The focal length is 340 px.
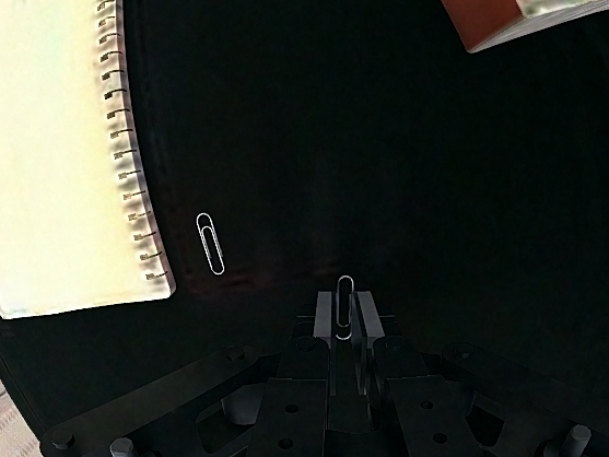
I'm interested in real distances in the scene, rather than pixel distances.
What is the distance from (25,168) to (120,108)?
0.234ft

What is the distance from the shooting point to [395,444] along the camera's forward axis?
0.172 feet

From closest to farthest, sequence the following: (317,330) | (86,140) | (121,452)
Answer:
(121,452) → (317,330) → (86,140)

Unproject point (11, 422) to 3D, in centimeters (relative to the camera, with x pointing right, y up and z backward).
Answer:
(-57.4, -36.7, -41.1)

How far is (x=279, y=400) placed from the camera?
5.9cm

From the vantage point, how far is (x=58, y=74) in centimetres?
12.5

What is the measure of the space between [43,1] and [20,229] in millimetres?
124

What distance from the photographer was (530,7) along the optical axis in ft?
0.232

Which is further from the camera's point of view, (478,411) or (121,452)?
(478,411)

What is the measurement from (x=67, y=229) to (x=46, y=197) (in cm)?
2.1

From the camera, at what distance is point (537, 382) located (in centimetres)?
6.1

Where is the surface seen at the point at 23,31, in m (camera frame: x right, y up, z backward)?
(-0.156, 0.106, -0.120)

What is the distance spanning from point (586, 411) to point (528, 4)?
4.31 inches

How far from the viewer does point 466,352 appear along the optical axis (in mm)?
76

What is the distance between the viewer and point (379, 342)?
8.7cm

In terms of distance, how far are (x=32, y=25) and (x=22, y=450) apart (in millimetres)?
690

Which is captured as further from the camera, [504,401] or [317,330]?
[317,330]

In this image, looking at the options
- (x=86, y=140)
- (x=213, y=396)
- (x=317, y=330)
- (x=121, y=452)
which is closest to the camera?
(x=121, y=452)

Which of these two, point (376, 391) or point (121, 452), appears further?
point (376, 391)

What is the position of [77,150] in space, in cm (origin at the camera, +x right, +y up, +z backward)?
(-10.7, 3.6, -13.3)

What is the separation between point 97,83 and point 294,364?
0.464 ft

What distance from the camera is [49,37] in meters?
0.121

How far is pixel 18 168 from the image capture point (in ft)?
0.450
